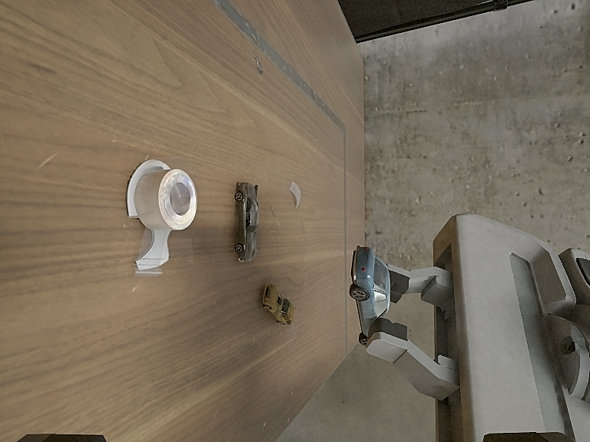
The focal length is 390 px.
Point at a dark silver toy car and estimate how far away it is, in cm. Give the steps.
Position in the image: (244, 189)
Edges: (246, 182), (246, 261)
Span in pixels = 261 - 182 = 79 px
True span ≈ 7.9 cm
Depth = focal length * true span / span in pixels = 390 * 7.9 / 79 = 39.0 cm
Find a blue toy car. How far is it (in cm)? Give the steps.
Position in the image: (366, 287)
Edges: (351, 296), (390, 296)
Span in pixels = 390 - 351 = 39 px
True span ≈ 2.2 cm
Depth = focal length * true span / span in pixels = 390 * 2.2 / 39 = 22.0 cm
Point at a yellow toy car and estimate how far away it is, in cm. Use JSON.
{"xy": [271, 301], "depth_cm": 43.9}
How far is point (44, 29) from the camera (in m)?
0.204
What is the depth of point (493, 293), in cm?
24.2
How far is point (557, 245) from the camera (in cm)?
89.3
